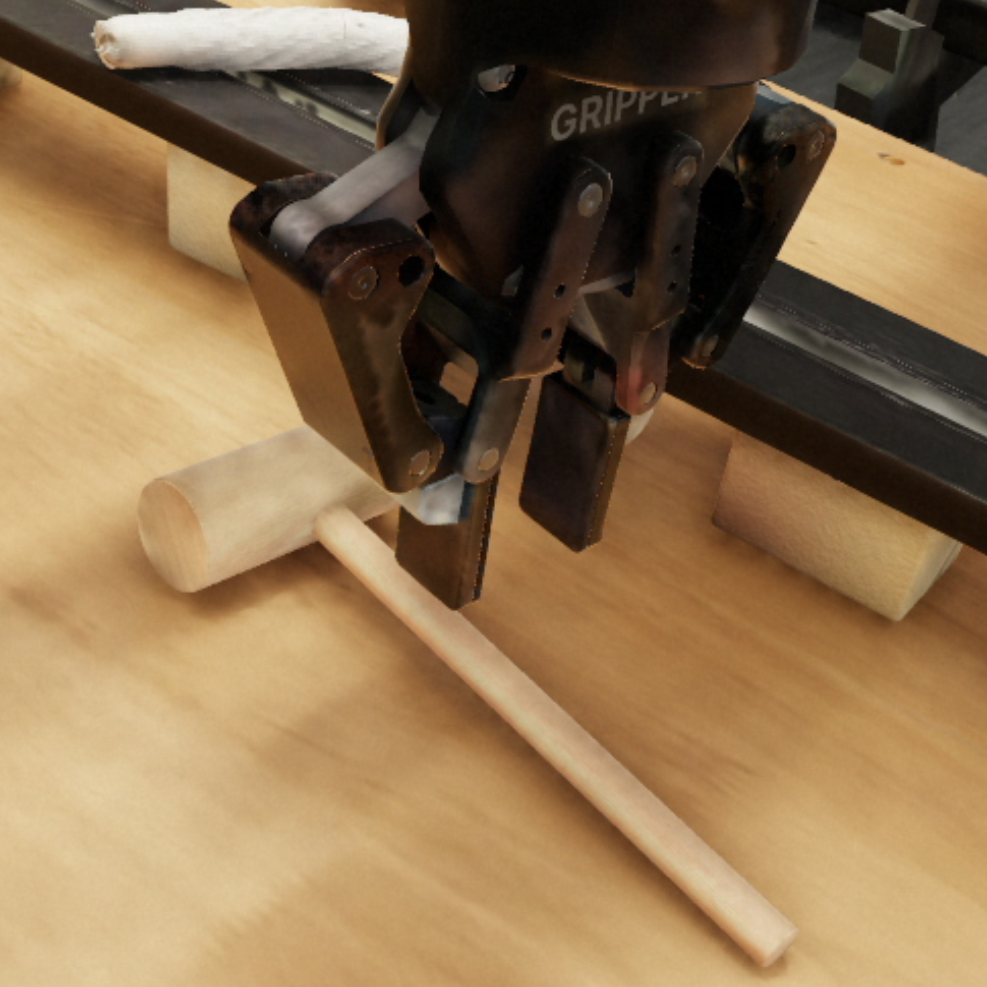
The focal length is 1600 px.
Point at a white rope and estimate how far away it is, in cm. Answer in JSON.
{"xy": [385, 51], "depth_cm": 48.8}
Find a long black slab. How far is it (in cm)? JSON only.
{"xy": [863, 446], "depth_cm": 38.5}
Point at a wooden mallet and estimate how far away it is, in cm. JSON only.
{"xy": [186, 542], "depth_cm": 37.0}
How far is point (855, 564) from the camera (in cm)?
42.0
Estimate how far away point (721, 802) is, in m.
0.361
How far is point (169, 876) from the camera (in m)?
0.319
